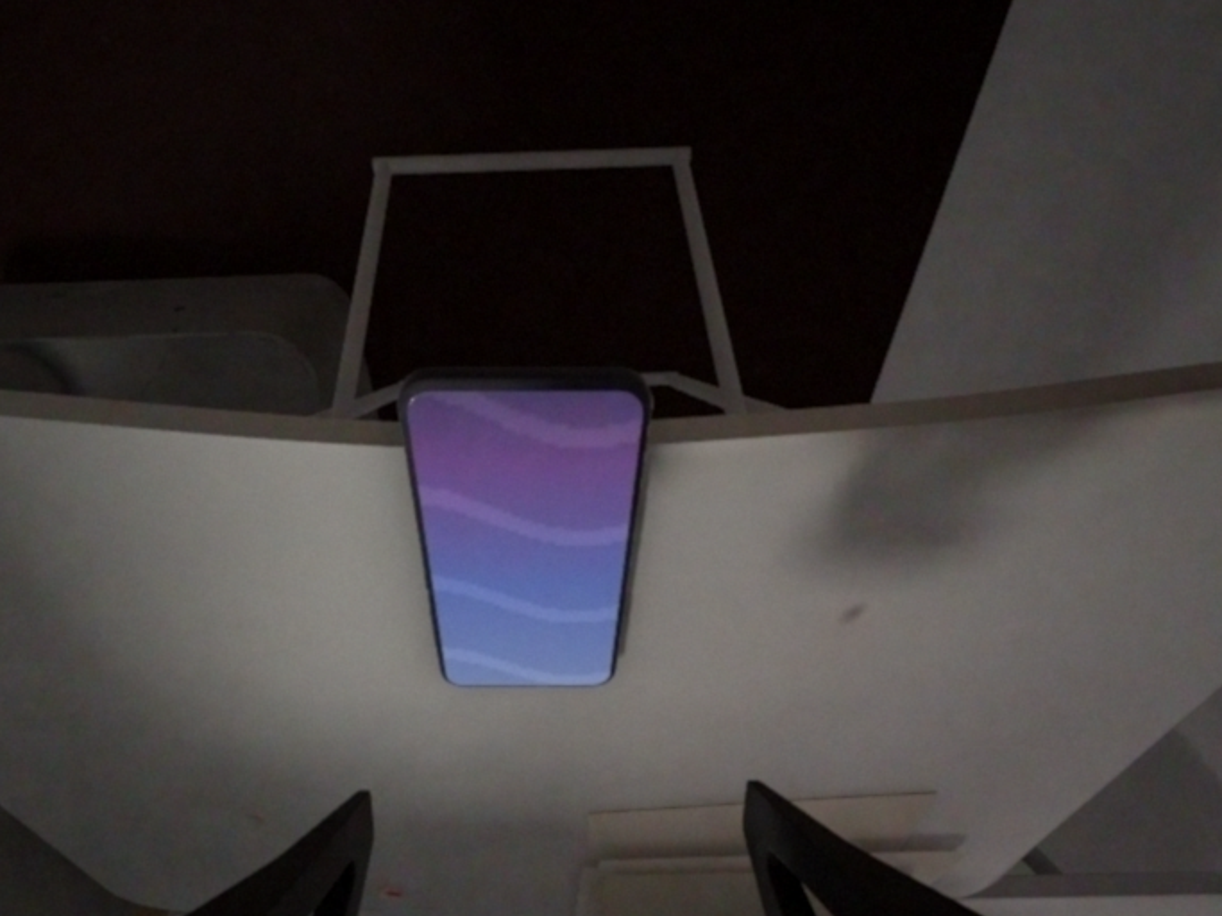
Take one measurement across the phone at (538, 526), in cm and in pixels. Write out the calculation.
Physical size ≈ 6.8 cm
Edges: (416, 526), (634, 526)
Size in pixels = 634 - 416 = 218 px
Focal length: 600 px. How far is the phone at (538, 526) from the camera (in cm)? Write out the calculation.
Depth = focal length * physical size / size in pixels = 600 * 6.8 / 218 = 18.7 cm
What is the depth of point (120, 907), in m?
0.491
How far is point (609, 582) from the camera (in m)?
0.204
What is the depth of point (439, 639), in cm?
22.3
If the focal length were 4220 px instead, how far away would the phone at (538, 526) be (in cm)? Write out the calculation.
Depth = focal length * physical size / size in pixels = 4220 * 6.8 / 218 = 131.6 cm
